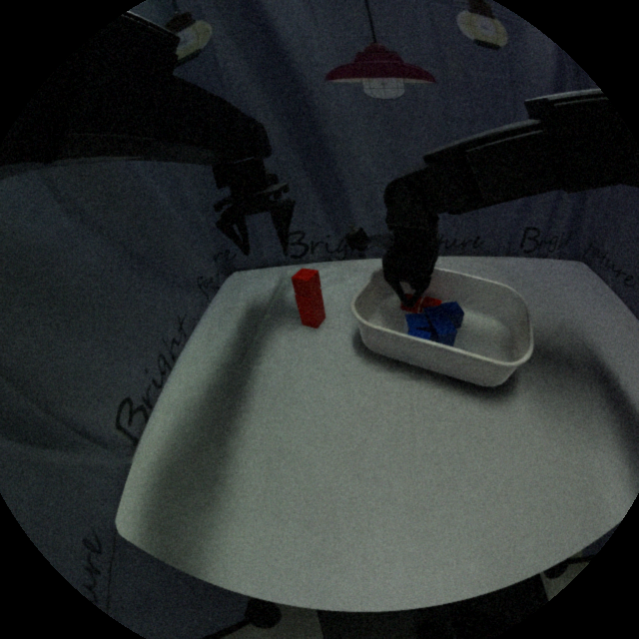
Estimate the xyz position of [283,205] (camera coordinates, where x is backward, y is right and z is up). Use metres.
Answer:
(-0.307, -0.048, 0.152)

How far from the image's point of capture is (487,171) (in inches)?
7.24

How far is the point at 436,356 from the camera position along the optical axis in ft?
0.933

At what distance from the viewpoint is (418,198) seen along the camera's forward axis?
241 millimetres

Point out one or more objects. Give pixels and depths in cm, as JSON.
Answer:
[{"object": "red block", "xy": [307, 277], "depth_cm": 36.9}]

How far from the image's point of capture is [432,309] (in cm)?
35.8

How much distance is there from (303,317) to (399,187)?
253mm

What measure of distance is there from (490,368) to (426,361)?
3.38 inches

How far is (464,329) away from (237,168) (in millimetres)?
409

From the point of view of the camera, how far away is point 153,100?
95 mm

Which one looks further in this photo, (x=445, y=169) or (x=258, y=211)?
(x=258, y=211)

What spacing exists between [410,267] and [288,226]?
0.636ft

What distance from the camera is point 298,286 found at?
380 millimetres

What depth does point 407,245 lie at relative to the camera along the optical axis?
0.304 metres

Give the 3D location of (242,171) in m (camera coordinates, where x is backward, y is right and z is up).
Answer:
(-0.276, -0.101, 0.193)

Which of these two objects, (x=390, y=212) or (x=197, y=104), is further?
(x=390, y=212)

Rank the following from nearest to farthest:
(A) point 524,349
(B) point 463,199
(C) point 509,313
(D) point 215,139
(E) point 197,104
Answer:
(E) point 197,104, (D) point 215,139, (B) point 463,199, (A) point 524,349, (C) point 509,313

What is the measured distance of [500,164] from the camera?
0.562 feet
